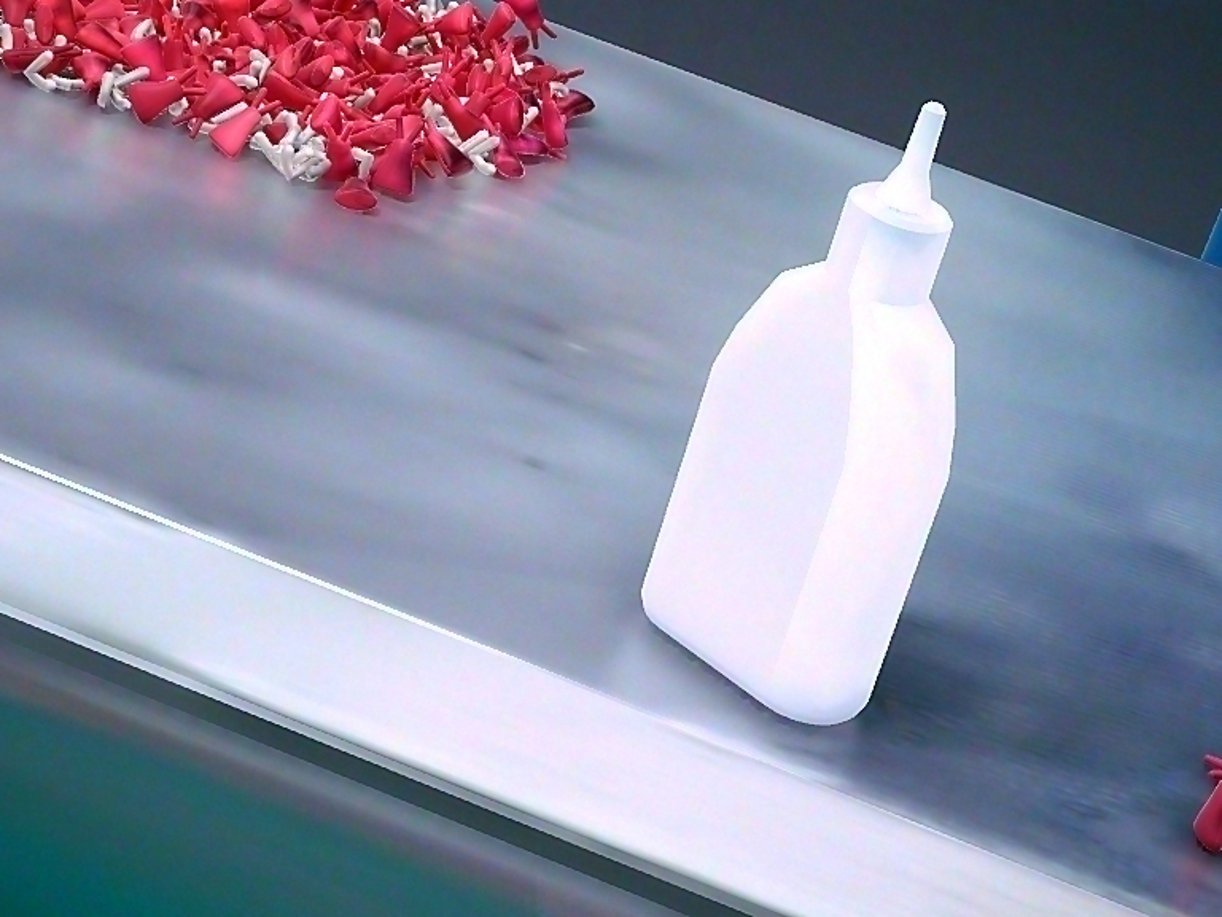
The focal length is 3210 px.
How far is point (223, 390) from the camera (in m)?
0.553
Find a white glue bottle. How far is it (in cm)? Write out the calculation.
Location: (863, 414)
Edges: (736, 684), (905, 211)
Apparent size = √((905 − 736)² + (684 − 211)²) = 502 px
Physical size ≈ 8.2 cm
Depth = focal length × physical size ÷ apparent size = 3210 × 8.2 ÷ 502 = 52.4 cm
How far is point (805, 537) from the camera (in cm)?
49.4
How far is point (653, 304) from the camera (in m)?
0.642
